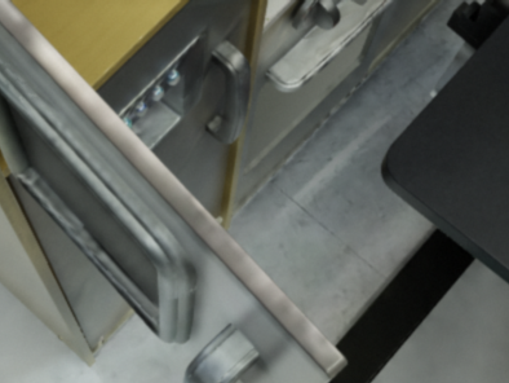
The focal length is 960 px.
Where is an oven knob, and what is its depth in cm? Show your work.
Location: (324, 18)
Endpoints: (306, 14), (339, 14)
Span in the image = 339 - 306 = 33 px
Actual span ~ 3.1 cm
Depth = focal length * actual span / span in the image = 960 * 3.1 / 33 = 90.2 cm
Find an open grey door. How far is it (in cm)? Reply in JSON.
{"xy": [203, 268], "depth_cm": 37.3}
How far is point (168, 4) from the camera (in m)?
0.638
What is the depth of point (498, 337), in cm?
134.8
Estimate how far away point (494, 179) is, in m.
0.656
